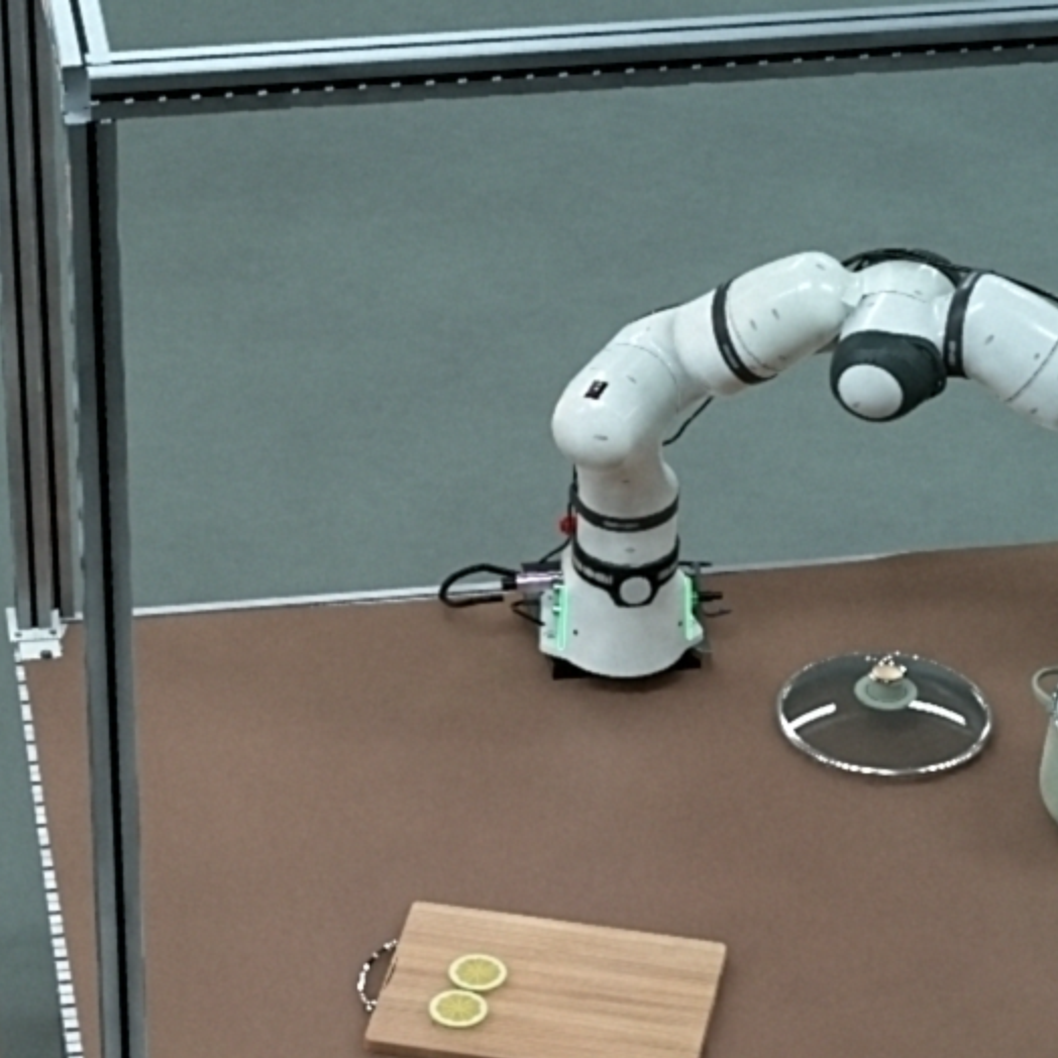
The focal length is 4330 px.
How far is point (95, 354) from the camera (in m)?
3.483
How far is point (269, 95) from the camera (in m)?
3.371
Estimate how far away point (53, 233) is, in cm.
475.6
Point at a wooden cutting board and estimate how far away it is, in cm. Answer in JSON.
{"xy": [639, 1010], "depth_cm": 440.7}
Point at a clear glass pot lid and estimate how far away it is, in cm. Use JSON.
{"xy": [933, 711], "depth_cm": 482.5}
